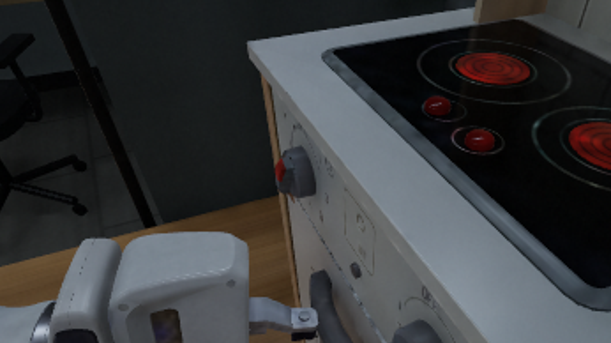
- How far into the scene is the spot at pixel (352,23), counting from the camera?
- 87.2 cm
- Would you say the spot at pixel (170,230) lies more than 140 cm from where the camera is?
- no
- How far apart are the spot at pixel (186,289) and the spot at pixel (352,23) in real space, point to point?
- 72.0 cm
- Pick the nearer of the spot at pixel (428,32) and the spot at pixel (112,274).
- the spot at pixel (112,274)
- From the camera, how far is the spot at pixel (161,327)?
- 27.0 cm
- is the camera less than 10 cm away from the spot at pixel (186,289)
- no
- What depth would a depth sensor at the camera report for the spot at pixel (590,135)?
- 25.0 cm
